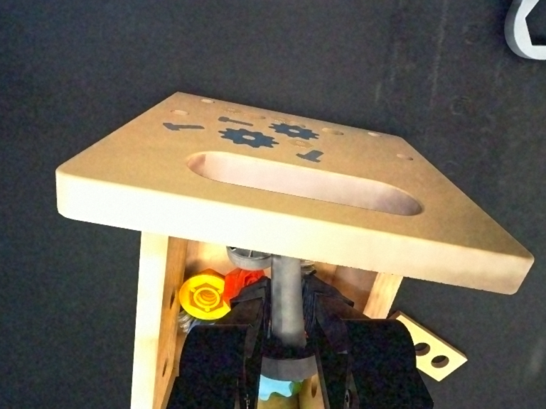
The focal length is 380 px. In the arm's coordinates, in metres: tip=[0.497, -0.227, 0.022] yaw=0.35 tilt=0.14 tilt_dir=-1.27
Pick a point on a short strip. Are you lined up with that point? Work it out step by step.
Short strip: at (443, 369)
Going straight down, the gripper lands at: (283, 239)
Offset right in the image: about 0.122 m
Offset up in the image: about -0.116 m
Image right, in the arm's axes = (cos(yaw), sin(yaw)) = (cos(0.35), sin(0.35)) = (0.939, 0.343)
Image up, in the arm's axes = (-sin(yaw), cos(yaw)) = (-0.343, 0.939)
Move = offset right * image right + offset up * image up = 0.122 * (0.939, 0.343) + (-0.116) * (-0.343, 0.939) = (0.154, -0.067) m
New position = tip + move = (0.497, -0.227) + (0.154, -0.067) = (0.651, -0.294) m
Distance to move = sqrt(0.154^2 + (-0.067)^2) = 0.168 m
Lined up (within 0.02 m)? 0.168 >= 0.02, so no
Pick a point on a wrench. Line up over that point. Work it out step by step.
Wrench: at (518, 15)
Going straight down, the gripper lands at: (283, 239)
Offset right in the image: about 0.112 m
Offset up in the image: about 0.122 m
Image right, in the arm's axes = (cos(yaw), sin(yaw)) = (cos(0.35), sin(0.35)) = (0.939, 0.343)
Image up, in the arm's axes = (-sin(yaw), cos(yaw)) = (-0.343, 0.939)
Move = offset right * image right + offset up * image up = 0.112 * (0.939, 0.343) + 0.122 * (-0.343, 0.939) = (0.063, 0.153) m
New position = tip + move = (0.497, -0.227) + (0.063, 0.153) = (0.560, -0.074) m
Distance to move = sqrt(0.063^2 + 0.153^2) = 0.165 m
Already lined up (within 0.02 m)? 0.165 >= 0.02, so no
